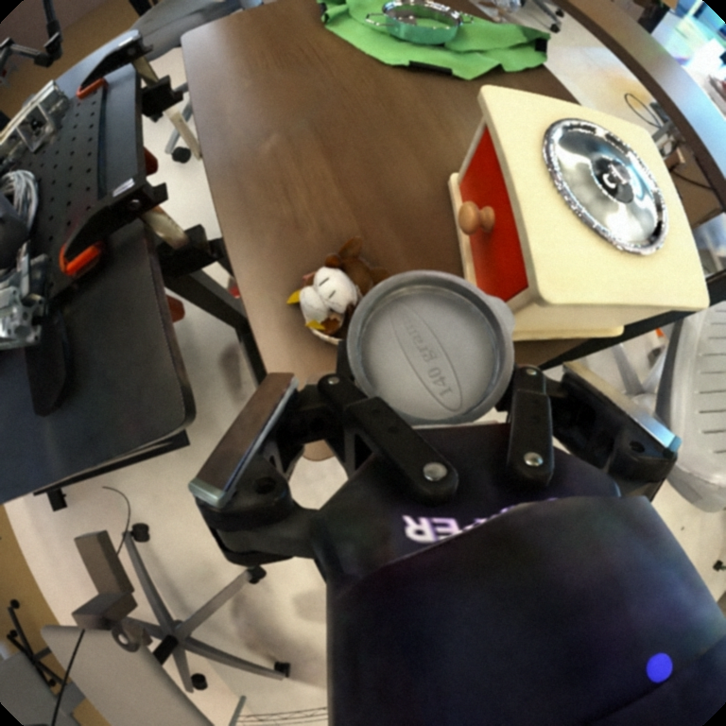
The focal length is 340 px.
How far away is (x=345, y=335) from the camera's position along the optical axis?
24.8cm

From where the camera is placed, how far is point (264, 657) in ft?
2.834

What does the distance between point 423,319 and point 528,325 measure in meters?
0.122

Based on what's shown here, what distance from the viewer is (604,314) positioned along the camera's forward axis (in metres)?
0.188

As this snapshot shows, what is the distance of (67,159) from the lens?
0.690 feet

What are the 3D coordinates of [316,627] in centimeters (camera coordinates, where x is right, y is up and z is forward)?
(-15.3, -86.2, 88.0)

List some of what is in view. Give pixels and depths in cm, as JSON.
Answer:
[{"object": "silver pot lid", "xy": [589, 171], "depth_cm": 14.4}]

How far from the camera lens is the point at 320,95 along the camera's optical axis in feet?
0.900

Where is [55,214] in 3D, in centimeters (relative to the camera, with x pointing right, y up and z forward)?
(-28.4, 13.7, 20.4)

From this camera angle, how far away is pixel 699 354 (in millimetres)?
434

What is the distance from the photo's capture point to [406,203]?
0.854 feet

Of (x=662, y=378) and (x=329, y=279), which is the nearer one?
(x=329, y=279)

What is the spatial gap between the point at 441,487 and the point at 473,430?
0.104 ft

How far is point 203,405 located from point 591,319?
0.995 metres

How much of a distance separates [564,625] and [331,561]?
4.9 cm

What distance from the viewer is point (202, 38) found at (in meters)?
0.293

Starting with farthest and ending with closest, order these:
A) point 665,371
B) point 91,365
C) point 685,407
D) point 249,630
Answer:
1. point 249,630
2. point 665,371
3. point 685,407
4. point 91,365

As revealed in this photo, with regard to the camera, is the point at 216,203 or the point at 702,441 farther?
the point at 702,441
